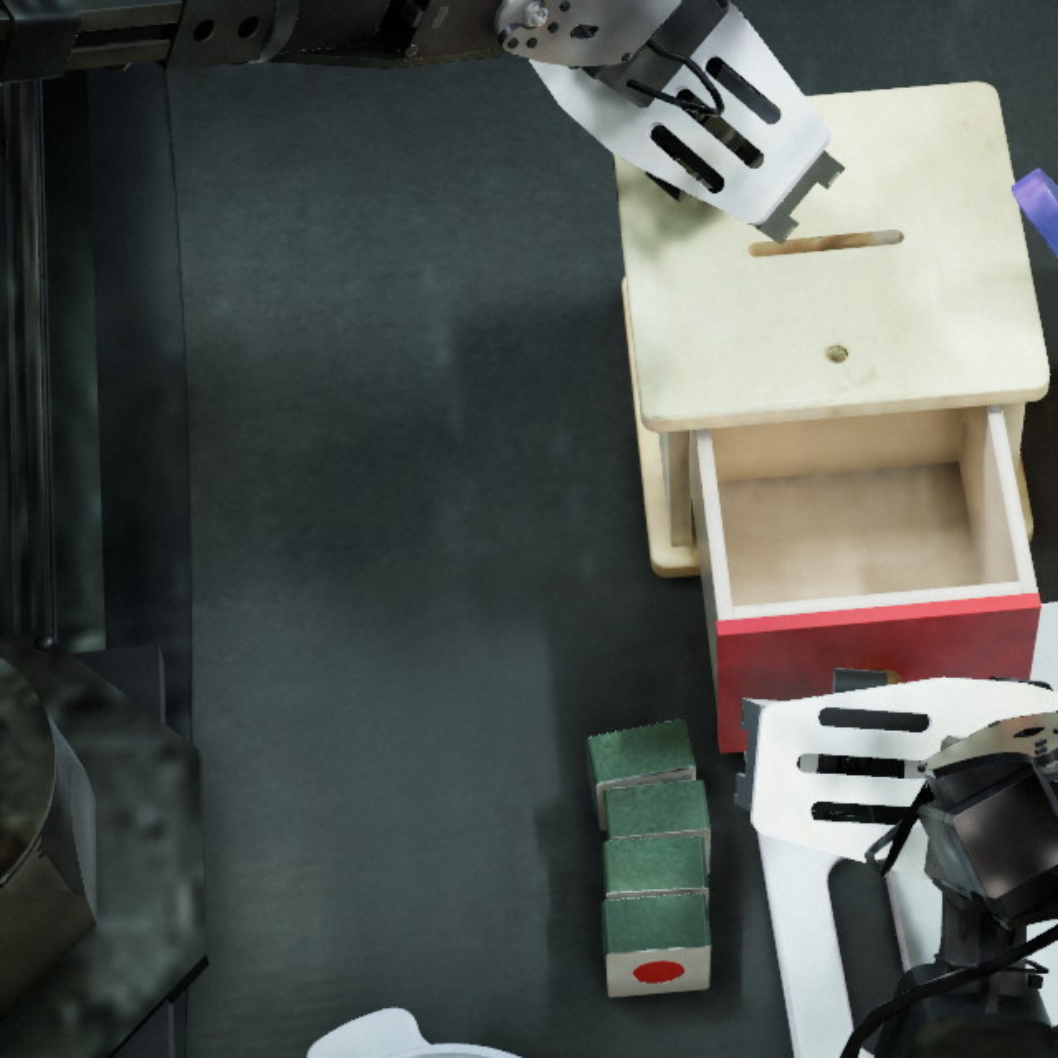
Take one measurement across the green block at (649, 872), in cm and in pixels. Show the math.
True span ≈ 3.7 cm
Edge pixels: (603, 872), (707, 872)
Span in the image = 707 - 603 = 104 px
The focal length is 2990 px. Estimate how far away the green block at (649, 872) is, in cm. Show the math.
Distance from the camera = focal length × true span / span in the image = 2990 × 3.7 / 104 = 106.4 cm
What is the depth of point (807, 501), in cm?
118.3
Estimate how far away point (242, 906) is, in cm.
111.2
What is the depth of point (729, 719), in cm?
110.4
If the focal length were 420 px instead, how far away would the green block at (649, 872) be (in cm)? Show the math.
Distance from the camera = focal length × true span / span in the image = 420 × 3.7 / 104 = 14.9 cm
